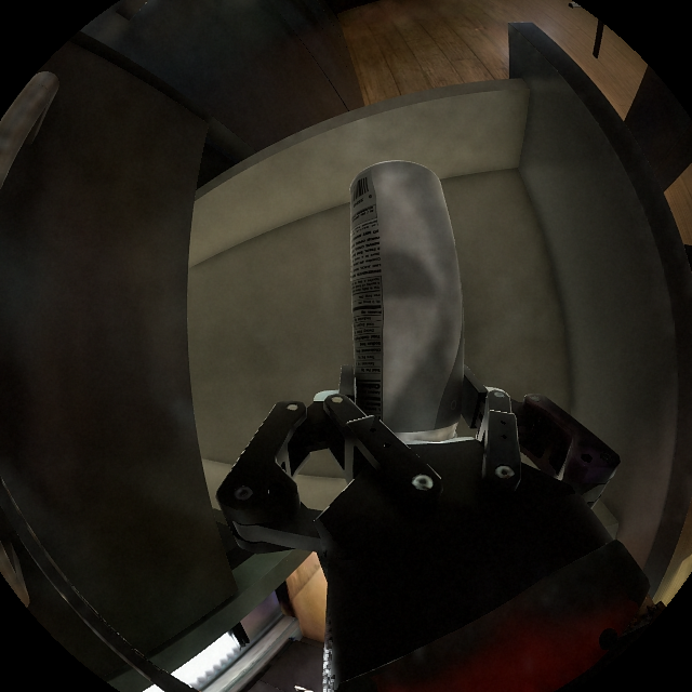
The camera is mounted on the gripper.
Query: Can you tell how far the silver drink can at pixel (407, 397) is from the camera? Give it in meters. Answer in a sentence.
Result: Relative to the camera, the silver drink can at pixel (407, 397) sits at a depth of 0.128 m.
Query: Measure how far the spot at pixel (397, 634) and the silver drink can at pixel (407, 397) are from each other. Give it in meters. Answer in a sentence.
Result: The distance of the spot at pixel (397, 634) from the silver drink can at pixel (407, 397) is about 0.106 m.
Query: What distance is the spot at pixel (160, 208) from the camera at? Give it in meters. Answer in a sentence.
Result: The range from the camera to the spot at pixel (160, 208) is 0.117 m.
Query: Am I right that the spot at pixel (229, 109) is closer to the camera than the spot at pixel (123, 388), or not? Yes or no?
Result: no
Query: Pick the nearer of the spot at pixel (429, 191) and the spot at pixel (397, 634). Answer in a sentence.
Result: Between the spot at pixel (429, 191) and the spot at pixel (397, 634), the one more in the foreground is the spot at pixel (397, 634).
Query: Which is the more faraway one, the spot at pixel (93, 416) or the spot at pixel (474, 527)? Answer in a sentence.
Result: In this photo, of the spot at pixel (93, 416) and the spot at pixel (474, 527), the more distant one is the spot at pixel (93, 416).
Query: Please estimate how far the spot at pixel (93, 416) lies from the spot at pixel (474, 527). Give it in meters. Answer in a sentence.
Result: Taking depth into account, the spot at pixel (93, 416) and the spot at pixel (474, 527) are 0.128 m apart.
